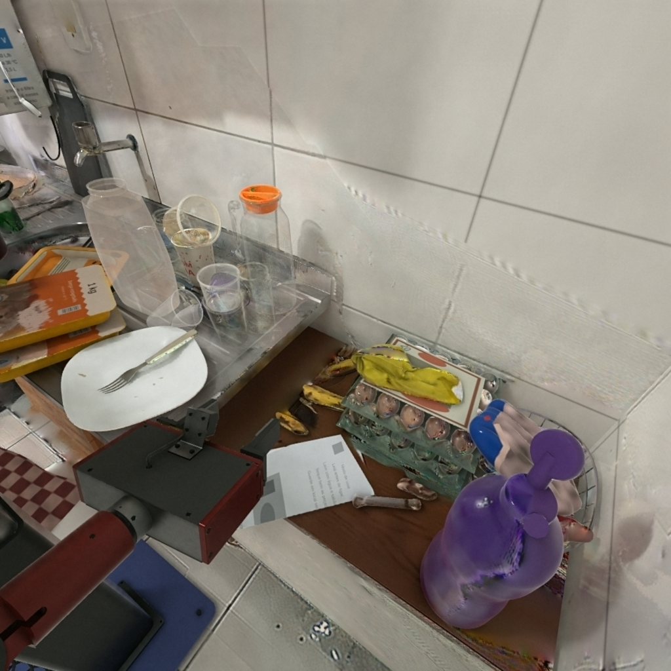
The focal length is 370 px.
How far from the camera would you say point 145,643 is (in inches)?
42.18

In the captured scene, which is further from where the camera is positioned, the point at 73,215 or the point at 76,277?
the point at 73,215

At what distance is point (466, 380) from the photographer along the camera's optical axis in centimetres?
68.6

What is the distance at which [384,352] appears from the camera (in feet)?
2.309

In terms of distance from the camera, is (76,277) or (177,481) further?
(76,277)

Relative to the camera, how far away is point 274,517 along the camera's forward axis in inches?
23.96

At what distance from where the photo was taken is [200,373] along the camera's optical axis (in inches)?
25.71

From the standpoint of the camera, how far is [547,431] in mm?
356

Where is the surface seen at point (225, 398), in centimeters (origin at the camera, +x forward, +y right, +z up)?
(65.9, -19.6, -11.1)

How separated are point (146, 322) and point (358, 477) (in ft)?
1.748

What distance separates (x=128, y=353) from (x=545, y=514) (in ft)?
2.281

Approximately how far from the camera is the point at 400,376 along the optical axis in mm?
664

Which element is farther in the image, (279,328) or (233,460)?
(279,328)

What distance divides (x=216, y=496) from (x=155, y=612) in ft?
3.816

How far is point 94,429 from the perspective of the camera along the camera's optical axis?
0.553 meters

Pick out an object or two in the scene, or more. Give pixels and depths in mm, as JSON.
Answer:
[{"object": "purple water bottle", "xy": [468, 561], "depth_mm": 388}, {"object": "white plate", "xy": [103, 411], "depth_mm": 599}, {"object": "cloudy plastic jug", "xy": [115, 223], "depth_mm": 638}, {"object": "orange food packet", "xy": [23, 364], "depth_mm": 622}, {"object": "clear glass", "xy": [231, 325], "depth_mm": 689}, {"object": "clear pitcher", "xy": [261, 232], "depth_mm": 678}]

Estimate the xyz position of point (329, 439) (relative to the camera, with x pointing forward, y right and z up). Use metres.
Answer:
(0.719, -0.011, -0.201)

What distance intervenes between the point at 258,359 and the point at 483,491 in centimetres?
45.2
